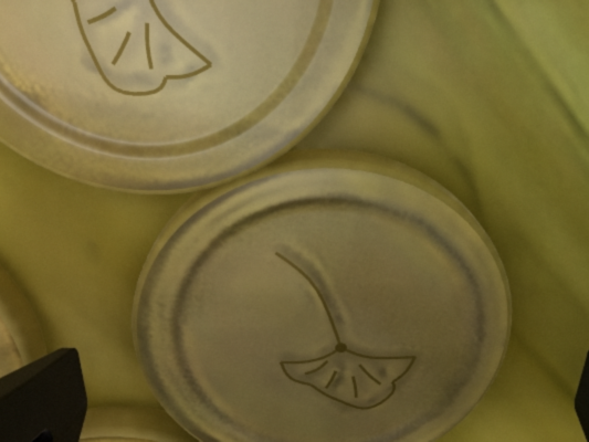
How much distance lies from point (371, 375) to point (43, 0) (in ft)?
0.31

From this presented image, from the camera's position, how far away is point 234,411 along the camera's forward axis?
12.3 cm

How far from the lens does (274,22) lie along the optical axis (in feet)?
0.29

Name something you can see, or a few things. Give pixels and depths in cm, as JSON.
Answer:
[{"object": "wooden coaster", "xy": [348, 318], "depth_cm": 11.3}]

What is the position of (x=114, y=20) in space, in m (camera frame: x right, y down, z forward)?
(-0.029, -0.032, 0.088)

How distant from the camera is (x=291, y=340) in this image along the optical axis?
115mm

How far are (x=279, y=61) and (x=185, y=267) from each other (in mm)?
43

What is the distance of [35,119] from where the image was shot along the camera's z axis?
9.4 cm

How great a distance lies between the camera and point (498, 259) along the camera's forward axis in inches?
4.22

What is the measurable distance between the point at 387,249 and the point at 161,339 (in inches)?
1.96

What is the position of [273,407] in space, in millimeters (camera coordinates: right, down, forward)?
(-5, 42, 123)

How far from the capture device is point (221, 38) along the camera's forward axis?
0.09m

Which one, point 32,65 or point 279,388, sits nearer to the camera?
point 32,65

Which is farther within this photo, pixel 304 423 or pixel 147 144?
pixel 304 423

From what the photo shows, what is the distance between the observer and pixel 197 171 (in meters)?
0.10

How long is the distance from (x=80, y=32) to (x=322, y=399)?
88 mm

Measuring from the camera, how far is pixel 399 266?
0.11 m
